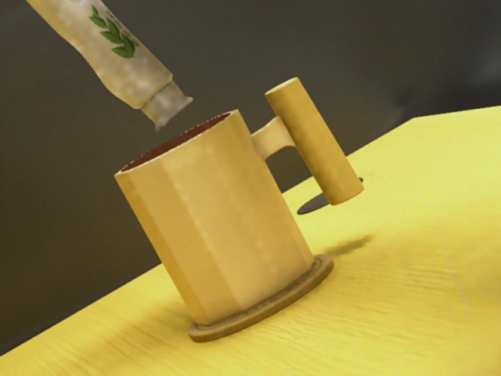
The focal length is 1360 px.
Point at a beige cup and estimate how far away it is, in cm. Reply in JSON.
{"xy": [178, 197], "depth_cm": 77.4}
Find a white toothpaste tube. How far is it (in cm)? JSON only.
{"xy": [129, 58], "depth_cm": 80.2}
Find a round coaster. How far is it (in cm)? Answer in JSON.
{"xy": [315, 272], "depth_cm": 79.4}
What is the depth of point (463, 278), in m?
0.645
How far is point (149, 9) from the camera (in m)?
1.130
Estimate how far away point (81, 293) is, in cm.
114.9
